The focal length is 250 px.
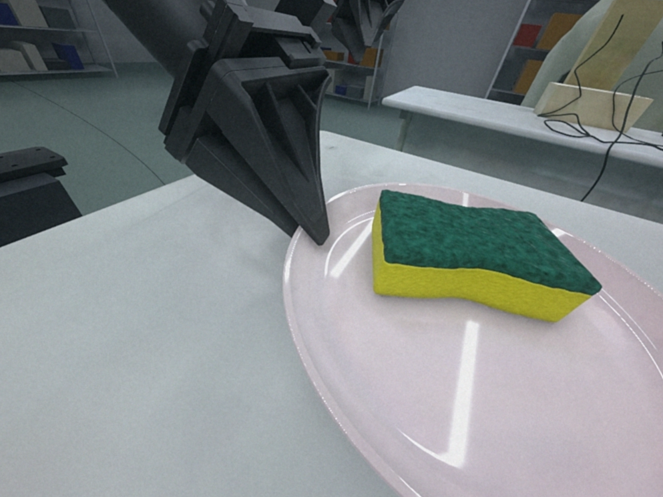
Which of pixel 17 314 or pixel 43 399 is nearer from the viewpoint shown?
pixel 43 399

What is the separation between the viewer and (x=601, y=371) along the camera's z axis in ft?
0.333

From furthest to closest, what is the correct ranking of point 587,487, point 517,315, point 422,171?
point 422,171 → point 517,315 → point 587,487

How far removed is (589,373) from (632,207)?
3.312 ft

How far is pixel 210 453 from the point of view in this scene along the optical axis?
0.115 meters

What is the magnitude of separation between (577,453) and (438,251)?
77 millimetres

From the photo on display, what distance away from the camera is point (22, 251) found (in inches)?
7.64

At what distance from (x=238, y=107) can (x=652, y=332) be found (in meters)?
0.212

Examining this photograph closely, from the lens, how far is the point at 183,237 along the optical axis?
0.227m

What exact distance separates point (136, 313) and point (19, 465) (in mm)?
77

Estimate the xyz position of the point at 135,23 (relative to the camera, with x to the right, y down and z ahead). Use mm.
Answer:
(-94, -108, 120)

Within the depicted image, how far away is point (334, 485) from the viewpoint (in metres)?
0.112

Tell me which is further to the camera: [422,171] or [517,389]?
[422,171]

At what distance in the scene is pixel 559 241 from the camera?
0.119m

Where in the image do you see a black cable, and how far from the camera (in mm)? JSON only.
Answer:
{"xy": [587, 133], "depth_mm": 681}

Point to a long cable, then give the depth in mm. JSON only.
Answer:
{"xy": [662, 45], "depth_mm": 731}

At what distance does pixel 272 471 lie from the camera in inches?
4.44

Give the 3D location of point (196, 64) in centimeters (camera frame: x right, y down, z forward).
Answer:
(-5.5, -7.5, 10.1)

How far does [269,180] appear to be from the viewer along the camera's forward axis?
11.7cm
